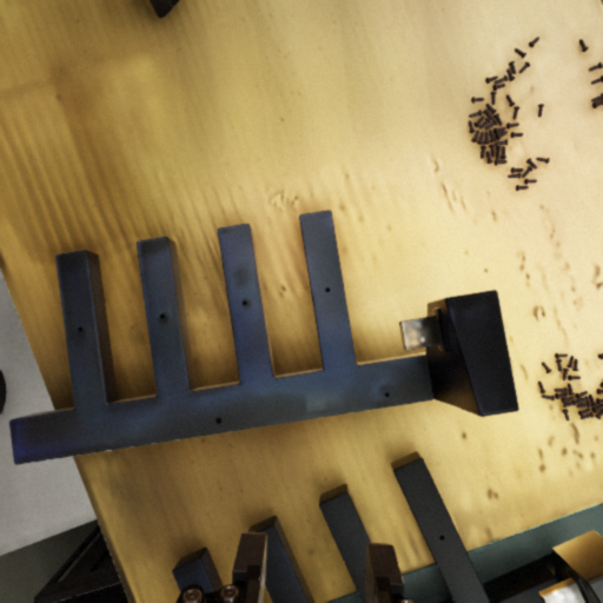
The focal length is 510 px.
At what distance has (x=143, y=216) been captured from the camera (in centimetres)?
26.2

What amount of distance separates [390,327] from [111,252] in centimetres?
15.0

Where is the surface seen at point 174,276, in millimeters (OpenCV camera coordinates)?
(-63, -13, 250)

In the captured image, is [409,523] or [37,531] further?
[37,531]

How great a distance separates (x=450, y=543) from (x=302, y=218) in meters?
0.17

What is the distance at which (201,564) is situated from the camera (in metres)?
0.25

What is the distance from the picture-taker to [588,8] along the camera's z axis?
0.839 ft

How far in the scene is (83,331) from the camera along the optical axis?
0.809 ft

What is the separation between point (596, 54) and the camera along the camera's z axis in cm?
25.6

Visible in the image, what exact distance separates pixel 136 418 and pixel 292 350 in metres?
0.08

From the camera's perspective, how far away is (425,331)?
0.20 m

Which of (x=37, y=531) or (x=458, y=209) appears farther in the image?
(x=37, y=531)

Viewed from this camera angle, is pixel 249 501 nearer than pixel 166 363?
No

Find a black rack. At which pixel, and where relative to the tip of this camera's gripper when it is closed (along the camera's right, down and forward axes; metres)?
(463,337), offset (0.056, -0.071, 0.024)

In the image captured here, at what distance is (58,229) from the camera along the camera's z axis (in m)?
0.26

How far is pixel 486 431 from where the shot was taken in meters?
0.26

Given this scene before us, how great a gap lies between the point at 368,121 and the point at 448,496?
0.652ft

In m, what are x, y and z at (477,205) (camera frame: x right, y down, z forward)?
(0.090, -0.049, 0.260)
